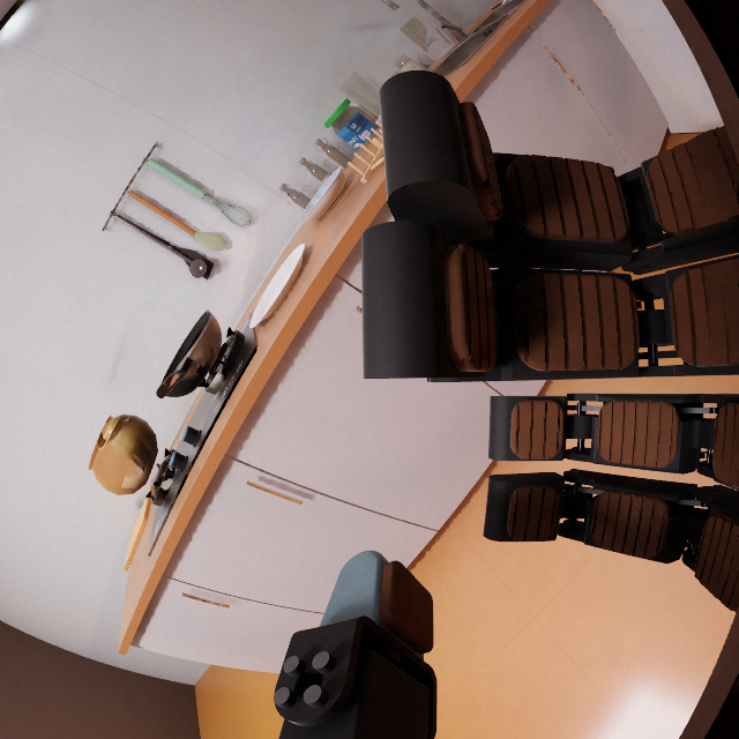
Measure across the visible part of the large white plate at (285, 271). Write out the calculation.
Actual size ~ 24.0 cm
Edges: (253, 327), (304, 245)
Apparent size = sqrt((304 - 253)**2 + (327 - 245)**2) = 97 px
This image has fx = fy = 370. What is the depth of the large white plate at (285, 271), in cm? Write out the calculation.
Distance from the camera = focal length * actual size / apparent size = 370 * 24.0 / 97 = 91.5 cm
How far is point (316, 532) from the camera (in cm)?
93.5
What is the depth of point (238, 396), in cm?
74.5
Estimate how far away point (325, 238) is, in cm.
81.8
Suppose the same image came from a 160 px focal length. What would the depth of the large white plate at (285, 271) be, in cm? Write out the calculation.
Distance from the camera = focal length * actual size / apparent size = 160 * 24.0 / 97 = 39.6 cm
